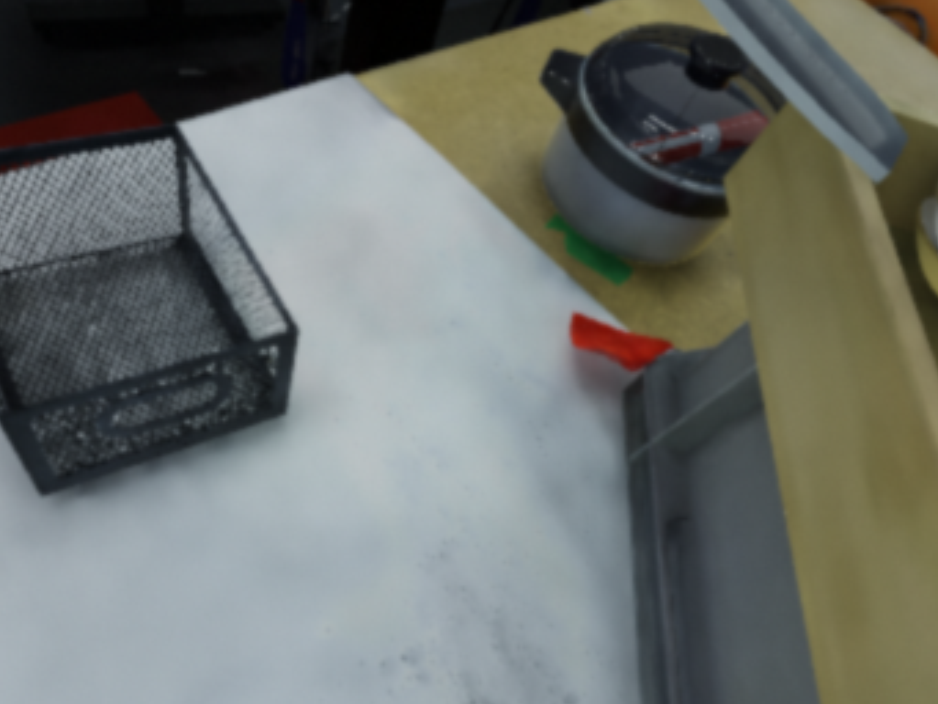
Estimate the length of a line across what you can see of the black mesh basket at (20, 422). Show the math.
True size ≈ 12.6 cm
Edge pixels: (47, 143), (180, 450)
Size in the image = √((180 - 47)² + (450 - 143)²) = 335 px
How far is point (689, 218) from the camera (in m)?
0.34
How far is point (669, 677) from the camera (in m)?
0.24
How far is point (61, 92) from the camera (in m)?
1.32
